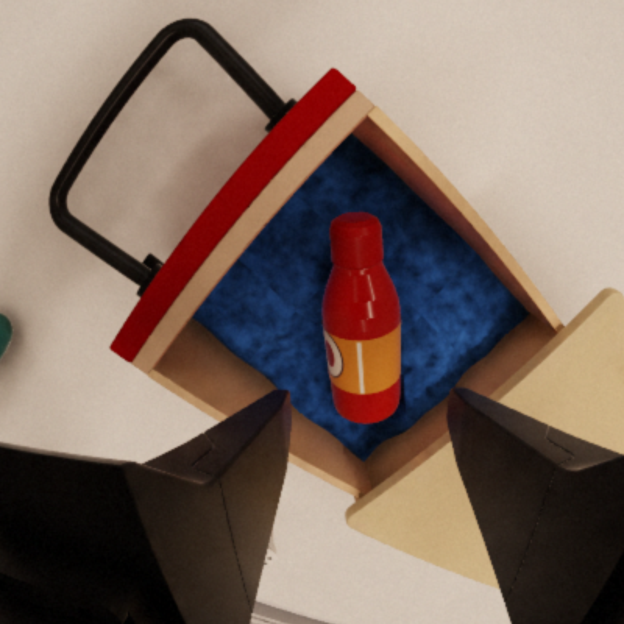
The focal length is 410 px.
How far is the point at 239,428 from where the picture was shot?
0.256ft

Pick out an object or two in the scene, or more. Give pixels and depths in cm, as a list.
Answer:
- drawer (170,308): 12.1 cm

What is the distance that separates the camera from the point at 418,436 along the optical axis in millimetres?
164

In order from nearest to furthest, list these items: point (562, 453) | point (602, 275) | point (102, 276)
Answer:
point (562, 453), point (102, 276), point (602, 275)

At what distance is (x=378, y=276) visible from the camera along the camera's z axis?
0.133m

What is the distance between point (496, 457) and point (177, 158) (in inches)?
7.42

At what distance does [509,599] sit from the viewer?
6.2 centimetres

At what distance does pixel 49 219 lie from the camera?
0.194m

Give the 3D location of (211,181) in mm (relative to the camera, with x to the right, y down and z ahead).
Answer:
(-51, -65, 196)

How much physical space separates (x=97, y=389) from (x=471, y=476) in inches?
9.15

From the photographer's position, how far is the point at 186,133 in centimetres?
18.5

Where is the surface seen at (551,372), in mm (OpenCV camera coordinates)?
(88, 21, 133)

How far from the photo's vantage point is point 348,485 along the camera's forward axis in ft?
0.514

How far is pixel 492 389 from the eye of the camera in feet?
0.484

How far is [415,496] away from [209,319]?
11.2 cm

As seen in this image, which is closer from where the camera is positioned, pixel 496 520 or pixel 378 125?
pixel 496 520

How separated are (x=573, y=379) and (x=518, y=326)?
32 millimetres

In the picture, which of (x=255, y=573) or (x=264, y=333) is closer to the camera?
(x=255, y=573)
